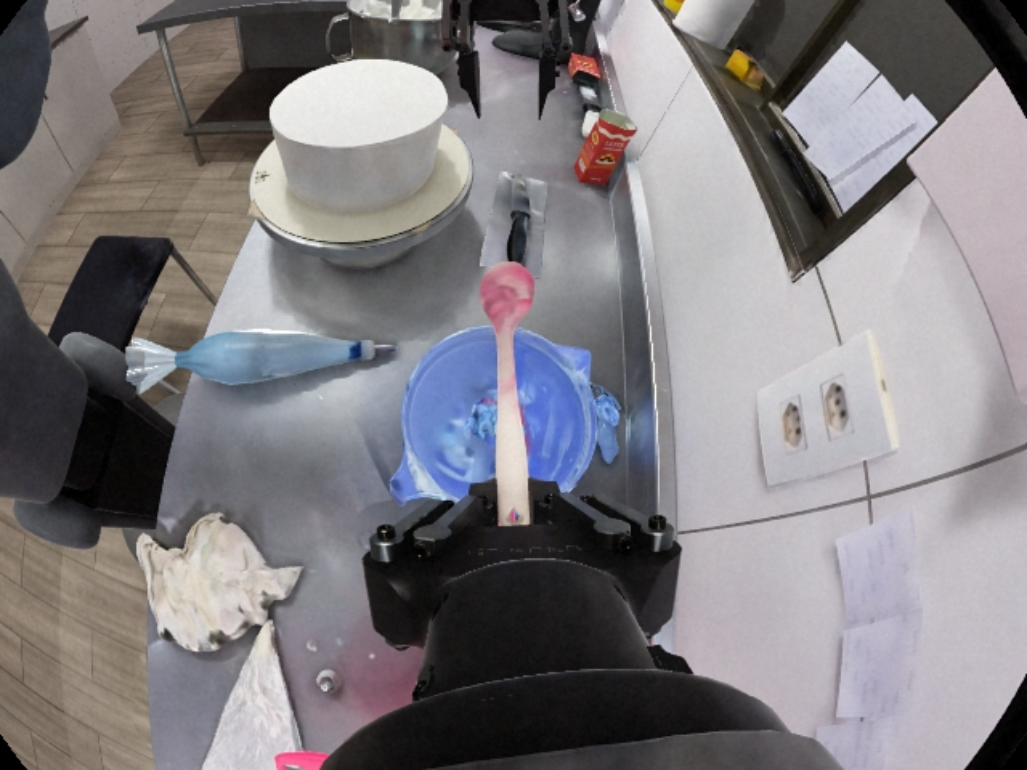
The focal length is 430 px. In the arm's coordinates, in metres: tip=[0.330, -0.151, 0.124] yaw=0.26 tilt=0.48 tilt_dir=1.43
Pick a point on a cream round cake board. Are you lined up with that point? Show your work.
Cream round cake board: at (451, 182)
Spot straight below the gripper: (472, 508)
Error right in the picture: about -0.031 m
Error up in the picture: about 0.377 m
Picture right, in the arm's axes = (cos(yaw), sin(yaw)) = (cos(0.26), sin(0.26)) = (0.966, 0.257)
Picture up, in the arm's axes = (-sin(yaw), cos(yaw)) = (-0.257, 0.966)
Move = error right * picture right + error up * picture up = -0.031 * (0.966, 0.257) + 0.377 * (-0.257, 0.966) = (-0.127, 0.356) m
New position = tip + move = (0.330, -0.151) + (-0.127, 0.356) = (0.203, 0.205) m
Length of the move = sqrt((-0.127)^2 + 0.356^2) = 0.378 m
Lined up (within 0.02 m)? 0.378 >= 0.02, so no
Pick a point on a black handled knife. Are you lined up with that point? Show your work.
Black handled knife: at (515, 238)
Spot straight below the gripper: (472, 508)
Error right in the picture: about 0.072 m
Error up in the picture: about 0.377 m
Picture right, in the arm's axes = (cos(yaw), sin(yaw)) = (cos(0.26), sin(0.26)) = (0.966, 0.257)
Picture up, in the arm's axes = (-sin(yaw), cos(yaw)) = (-0.257, 0.966)
Move = error right * picture right + error up * picture up = 0.072 * (0.966, 0.257) + 0.377 * (-0.257, 0.966) = (-0.027, 0.383) m
New position = tip + move = (0.330, -0.151) + (-0.027, 0.383) = (0.303, 0.232) m
Length of the move = sqrt((-0.027)^2 + 0.383^2) = 0.384 m
Lined up (within 0.02 m)? 0.384 >= 0.02, so no
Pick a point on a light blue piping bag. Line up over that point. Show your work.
Light blue piping bag: at (243, 350)
Spot straight below the gripper: (472, 508)
Error right in the picture: about -0.254 m
Error up in the picture: about 0.161 m
Picture right, in the arm's axes = (cos(yaw), sin(yaw)) = (cos(0.26), sin(0.26)) = (0.966, 0.257)
Picture up, in the arm's axes = (-sin(yaw), cos(yaw)) = (-0.257, 0.966)
Move = error right * picture right + error up * picture up = -0.254 * (0.966, 0.257) + 0.161 * (-0.257, 0.966) = (-0.287, 0.090) m
New position = tip + move = (0.330, -0.151) + (-0.287, 0.090) = (0.043, -0.061) m
Length of the move = sqrt((-0.287)^2 + 0.090^2) = 0.301 m
Lined up to begin with (within 0.02 m)? 0.301 >= 0.02, so no
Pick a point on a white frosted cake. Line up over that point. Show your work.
White frosted cake: at (389, 113)
Spot straight below the gripper: (472, 508)
Error right in the picture: about -0.110 m
Error up in the picture: about 0.373 m
Picture right, in the arm's axes = (cos(yaw), sin(yaw)) = (cos(0.26), sin(0.26)) = (0.966, 0.257)
Picture up, in the arm's axes = (-sin(yaw), cos(yaw)) = (-0.257, 0.966)
Move = error right * picture right + error up * picture up = -0.110 * (0.966, 0.257) + 0.373 * (-0.257, 0.966) = (-0.202, 0.332) m
New position = tip + move = (0.330, -0.151) + (-0.202, 0.332) = (0.128, 0.181) m
Length of the move = sqrt((-0.202)^2 + 0.332^2) = 0.389 m
Lined up to begin with (within 0.02 m)? 0.389 >= 0.02, so no
